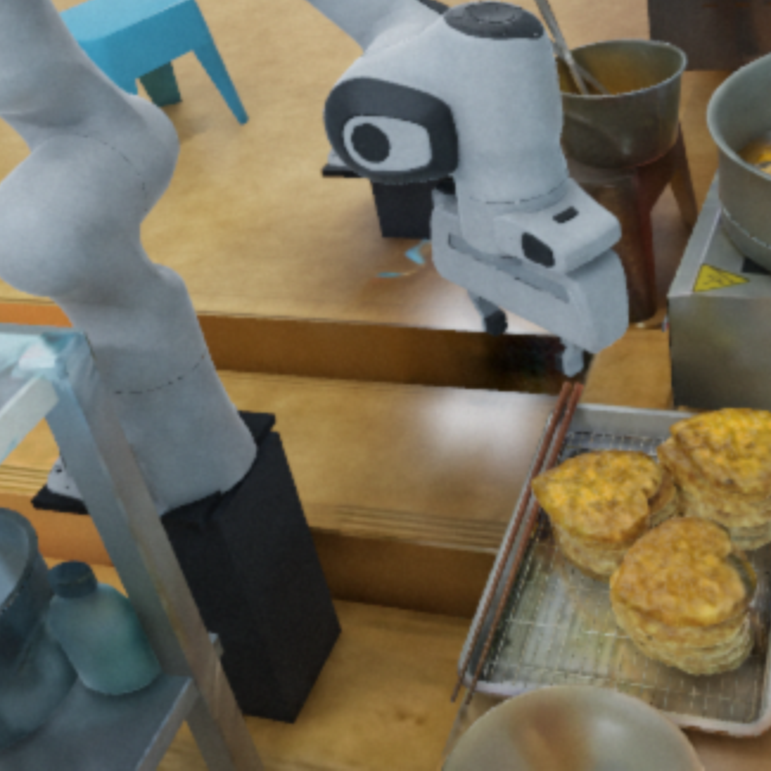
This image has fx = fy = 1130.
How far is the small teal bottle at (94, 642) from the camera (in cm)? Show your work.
Physical span ≈ 6.6 cm
Opposite edges: (69, 655), (139, 619)
Apparent span = √((139 - 69)² + (655 - 619)²) = 79 px
Distance from the camera = focal length × physical span / apparent span = 1130 × 6.6 / 79 = 94.4 cm
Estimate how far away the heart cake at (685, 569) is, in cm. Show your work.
Physical span ≈ 12.5 cm
Opposite edges: (628, 549), (754, 595)
Apparent span = √((754 - 628)² + (595 - 549)²) = 134 px
Distance from the camera = focal length × physical span / apparent span = 1130 × 12.5 / 134 = 105.4 cm
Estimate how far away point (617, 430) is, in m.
1.322
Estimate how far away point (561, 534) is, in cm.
115.8
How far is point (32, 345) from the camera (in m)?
0.817
